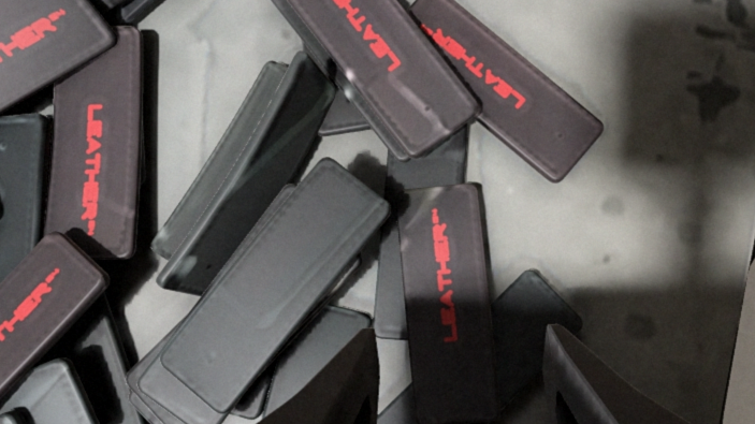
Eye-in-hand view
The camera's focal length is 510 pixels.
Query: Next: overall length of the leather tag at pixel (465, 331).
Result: It comes to about 6.4 centimetres.
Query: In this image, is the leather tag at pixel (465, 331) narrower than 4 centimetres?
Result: yes
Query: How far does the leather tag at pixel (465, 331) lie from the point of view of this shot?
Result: 13.7 centimetres.
